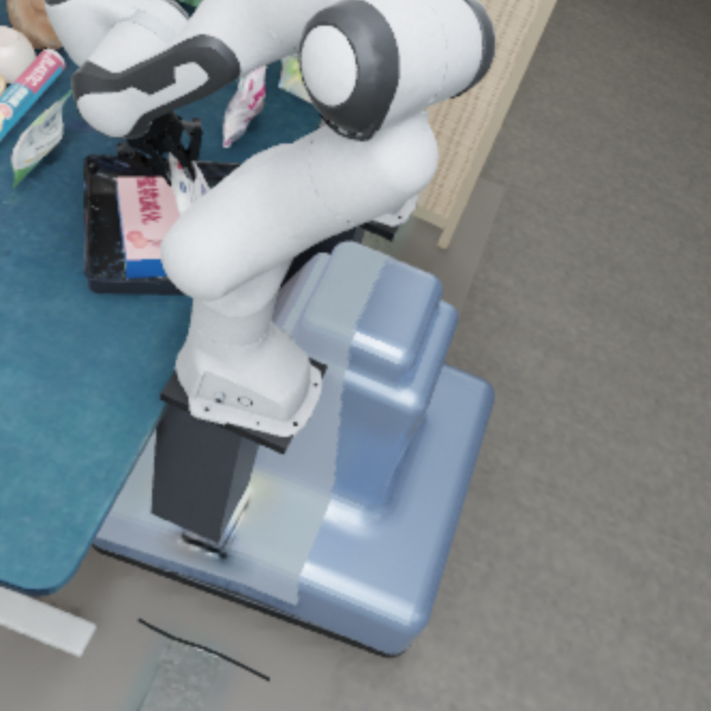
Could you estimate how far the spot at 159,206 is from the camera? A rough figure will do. approximately 1.5 metres
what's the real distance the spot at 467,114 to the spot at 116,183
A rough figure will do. approximately 1.1 metres
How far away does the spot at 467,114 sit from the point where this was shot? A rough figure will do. approximately 2.4 metres
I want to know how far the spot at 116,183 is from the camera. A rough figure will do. approximately 1.5 metres
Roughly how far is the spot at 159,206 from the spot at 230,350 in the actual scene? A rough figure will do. approximately 0.4 metres
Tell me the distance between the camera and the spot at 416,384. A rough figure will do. approximately 1.5 metres
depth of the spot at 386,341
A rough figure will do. approximately 1.4 metres
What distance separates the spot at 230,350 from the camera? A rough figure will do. approximately 1.2 metres
